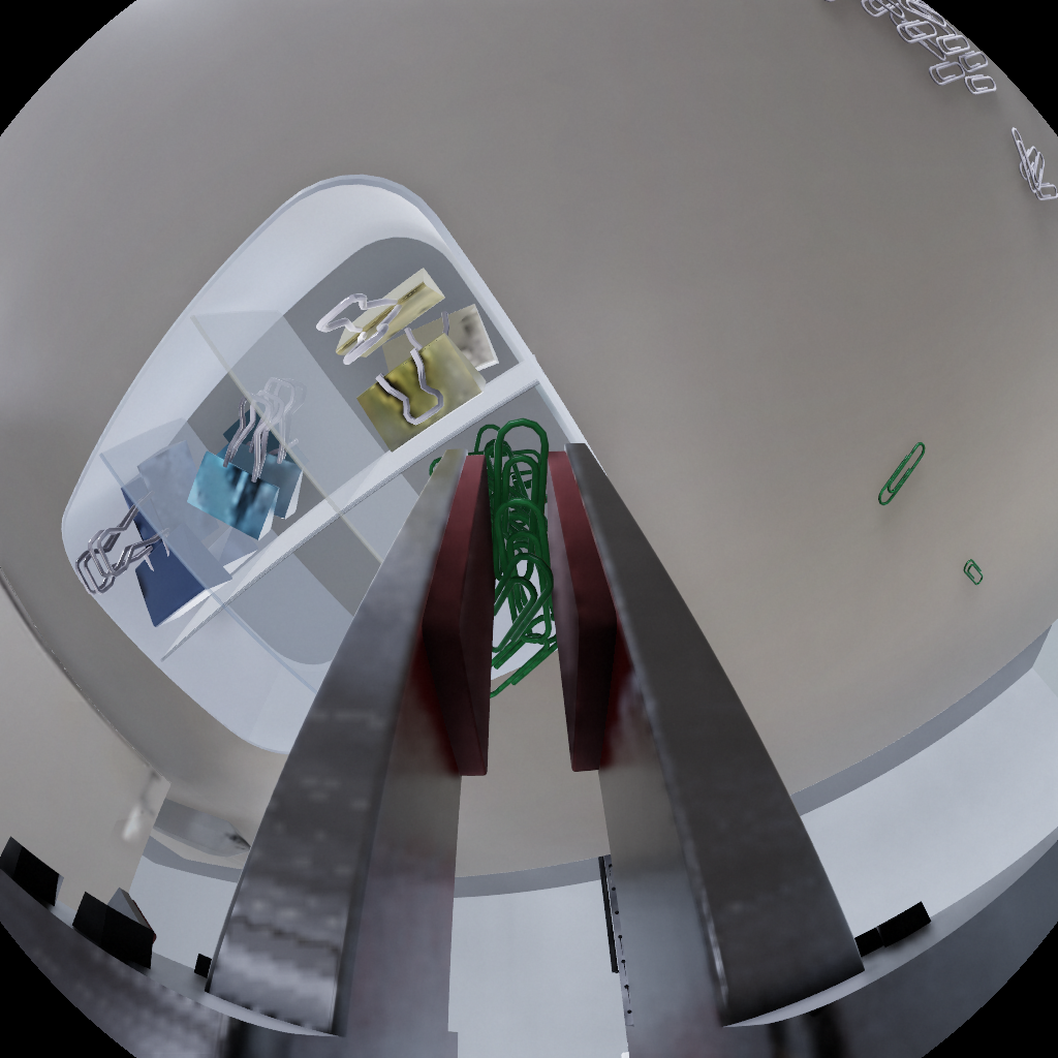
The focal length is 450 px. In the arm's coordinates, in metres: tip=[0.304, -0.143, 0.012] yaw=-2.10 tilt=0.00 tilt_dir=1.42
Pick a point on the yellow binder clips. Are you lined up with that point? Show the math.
Yellow binder clips: at (372, 328)
Where the gripper would land: (517, 433)
Offset right in the image ≈ -0.031 m
Offset up in the image ≈ 0.033 m
Image right, in the arm's axes = (cos(yaw), sin(yaw)) = (cos(-2.10), sin(-2.10)) = (-0.505, -0.863)
Image up, in the arm's axes = (-sin(yaw), cos(yaw)) = (0.863, -0.505)
Move = offset right × image right + offset up × image up = -0.031 × (-0.505, -0.863) + 0.033 × (0.863, -0.505) = (0.044, 0.010) m
Target = tip + move = (0.304, -0.143) + (0.044, 0.010) = (0.348, -0.133) m
Length of the move = √(0.044² + 0.010²) = 0.045 m
Lined up (within 0.02 m)? 0.045 ≥ 0.02, so no
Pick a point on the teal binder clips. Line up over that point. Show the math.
Teal binder clips: at (215, 492)
Where the gripper would land: (517, 433)
Offset right in the image ≈ -0.078 m
Offset up in the image ≈ 0.001 m
Image right, in the arm's axes = (cos(yaw), sin(yaw)) = (cos(-2.10), sin(-2.10)) = (-0.505, -0.863)
Image up, in the arm's axes = (-sin(yaw), cos(yaw)) = (0.863, -0.505)
Move = offset right × image right + offset up × image up = -0.078 × (-0.505, -0.863) + 0.001 × (0.863, -0.505) = (0.040, 0.067) m
Target = tip + move = (0.304, -0.143) + (0.040, 0.067) = (0.344, -0.076) m
Length of the move = √(0.040² + 0.067²) = 0.078 m
Lined up already (within 0.02 m)? 0.078 ≥ 0.02, so no
